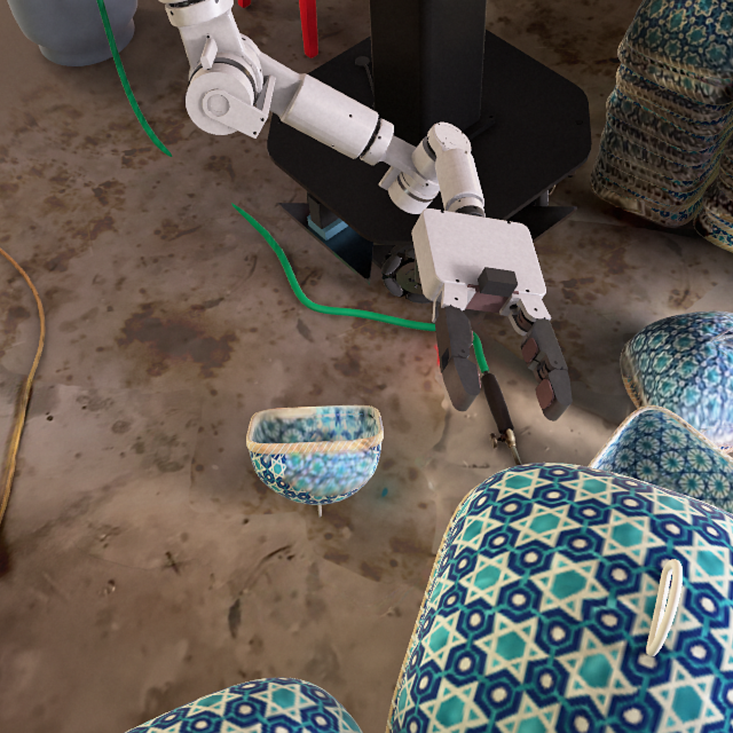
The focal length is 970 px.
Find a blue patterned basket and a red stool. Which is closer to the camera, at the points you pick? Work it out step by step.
Blue patterned basket: at (348, 448), depth ≈ 146.9 cm
Red stool: at (309, 31), depth ≈ 223.3 cm
Depths: 146.9 < 223.3
Closer to the camera: blue patterned basket
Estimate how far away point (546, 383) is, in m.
1.142
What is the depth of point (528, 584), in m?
0.483
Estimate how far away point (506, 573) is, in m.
0.495
